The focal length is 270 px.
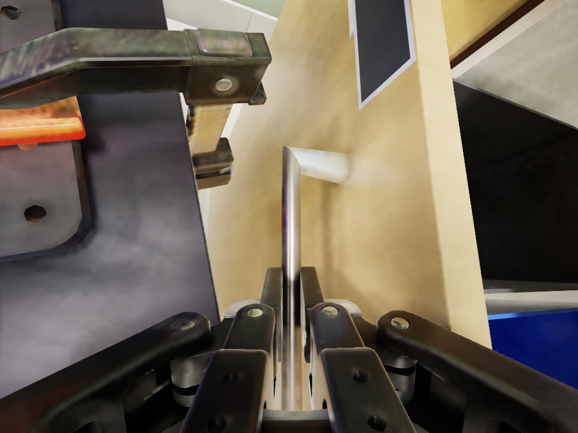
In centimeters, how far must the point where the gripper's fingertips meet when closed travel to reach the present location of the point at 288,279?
1.1

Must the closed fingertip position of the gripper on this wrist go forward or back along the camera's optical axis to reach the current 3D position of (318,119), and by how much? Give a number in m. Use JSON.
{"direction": "forward", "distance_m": 0.054}

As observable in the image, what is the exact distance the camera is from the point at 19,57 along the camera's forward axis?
77mm

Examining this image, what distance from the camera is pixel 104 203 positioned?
11.0 centimetres

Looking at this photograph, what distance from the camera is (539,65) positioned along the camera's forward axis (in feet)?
1.079

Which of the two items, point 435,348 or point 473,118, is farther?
point 473,118

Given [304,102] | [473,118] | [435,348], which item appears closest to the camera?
[435,348]

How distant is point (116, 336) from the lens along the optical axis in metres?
0.103

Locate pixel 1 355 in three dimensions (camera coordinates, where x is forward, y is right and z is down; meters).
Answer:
(0.090, -0.095, 0.046)

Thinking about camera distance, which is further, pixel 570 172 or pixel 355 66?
pixel 570 172

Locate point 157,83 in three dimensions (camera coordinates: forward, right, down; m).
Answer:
(0.096, -0.047, -0.047)

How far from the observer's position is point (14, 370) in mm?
90

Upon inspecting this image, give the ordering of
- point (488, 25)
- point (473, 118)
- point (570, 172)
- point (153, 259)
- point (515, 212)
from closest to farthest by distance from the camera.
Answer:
1. point (153, 259)
2. point (488, 25)
3. point (473, 118)
4. point (570, 172)
5. point (515, 212)

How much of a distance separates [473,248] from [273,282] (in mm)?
74

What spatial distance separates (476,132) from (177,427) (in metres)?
0.481

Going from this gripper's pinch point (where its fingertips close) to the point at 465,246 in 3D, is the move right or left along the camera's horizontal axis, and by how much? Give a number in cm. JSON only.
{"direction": "right", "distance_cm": 6.1}

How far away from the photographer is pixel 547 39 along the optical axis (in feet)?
0.963

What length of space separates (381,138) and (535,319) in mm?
511

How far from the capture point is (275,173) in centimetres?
25.4

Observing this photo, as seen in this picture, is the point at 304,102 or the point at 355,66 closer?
the point at 355,66

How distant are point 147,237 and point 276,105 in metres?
0.201

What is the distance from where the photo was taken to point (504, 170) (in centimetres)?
49.1

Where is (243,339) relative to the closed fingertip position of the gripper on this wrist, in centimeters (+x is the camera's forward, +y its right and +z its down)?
(-5.9, -1.2, -0.2)

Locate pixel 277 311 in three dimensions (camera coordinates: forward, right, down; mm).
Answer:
(89, -4, 31)

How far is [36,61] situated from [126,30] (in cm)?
2.6

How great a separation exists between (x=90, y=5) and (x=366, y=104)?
13.4 centimetres

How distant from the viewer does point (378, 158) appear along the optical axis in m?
0.122
